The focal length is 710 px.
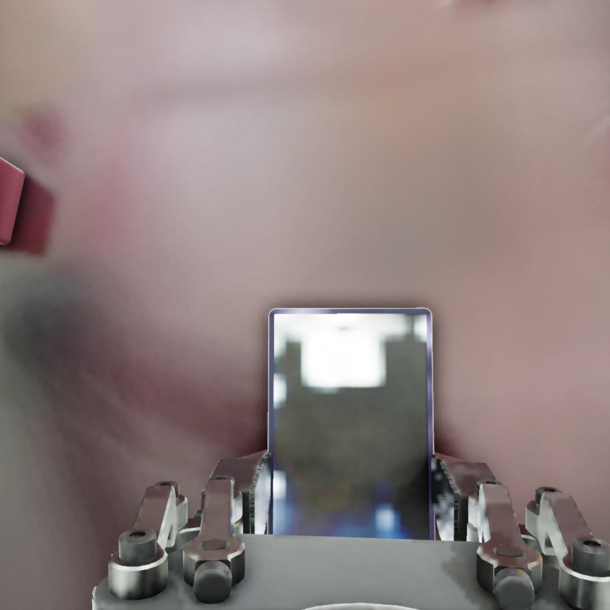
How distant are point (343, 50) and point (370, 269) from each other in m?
0.08

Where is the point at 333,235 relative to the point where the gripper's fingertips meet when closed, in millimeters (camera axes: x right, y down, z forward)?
(-5, -76, 11)

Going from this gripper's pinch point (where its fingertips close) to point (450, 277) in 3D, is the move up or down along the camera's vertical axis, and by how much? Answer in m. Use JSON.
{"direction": "up", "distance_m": 0.061}

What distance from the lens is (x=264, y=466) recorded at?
0.666ft

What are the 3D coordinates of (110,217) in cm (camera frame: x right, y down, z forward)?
(-6.9, -3.1, 25.2)

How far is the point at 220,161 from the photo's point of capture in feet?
0.83

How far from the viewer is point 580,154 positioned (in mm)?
247

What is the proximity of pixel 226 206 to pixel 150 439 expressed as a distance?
8.5 cm

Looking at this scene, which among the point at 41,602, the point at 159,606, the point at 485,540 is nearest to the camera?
the point at 159,606

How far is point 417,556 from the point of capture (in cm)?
13.7

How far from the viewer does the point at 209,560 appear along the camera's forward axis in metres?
0.12

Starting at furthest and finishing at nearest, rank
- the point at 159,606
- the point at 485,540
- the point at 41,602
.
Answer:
the point at 41,602
the point at 485,540
the point at 159,606

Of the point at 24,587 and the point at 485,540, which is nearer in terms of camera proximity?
the point at 485,540

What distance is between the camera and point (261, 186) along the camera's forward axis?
0.823ft

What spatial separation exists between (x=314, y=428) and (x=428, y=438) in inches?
1.38

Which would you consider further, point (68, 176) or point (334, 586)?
point (68, 176)

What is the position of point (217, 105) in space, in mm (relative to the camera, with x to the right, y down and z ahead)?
(-31, -71, 254)

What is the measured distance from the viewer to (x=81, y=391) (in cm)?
24.7

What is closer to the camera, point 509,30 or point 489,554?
point 489,554

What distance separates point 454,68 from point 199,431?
15.5 cm

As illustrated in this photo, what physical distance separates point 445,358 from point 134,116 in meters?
0.14

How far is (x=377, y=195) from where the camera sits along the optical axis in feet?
0.82

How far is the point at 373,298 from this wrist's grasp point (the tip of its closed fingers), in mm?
55

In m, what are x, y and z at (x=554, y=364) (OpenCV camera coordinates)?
(0.084, 0.020, 0.241)

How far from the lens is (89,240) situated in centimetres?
25.2

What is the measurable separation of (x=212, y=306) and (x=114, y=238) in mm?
43

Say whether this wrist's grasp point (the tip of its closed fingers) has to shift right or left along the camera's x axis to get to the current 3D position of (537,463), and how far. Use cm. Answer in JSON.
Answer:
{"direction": "right", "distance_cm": 6.3}
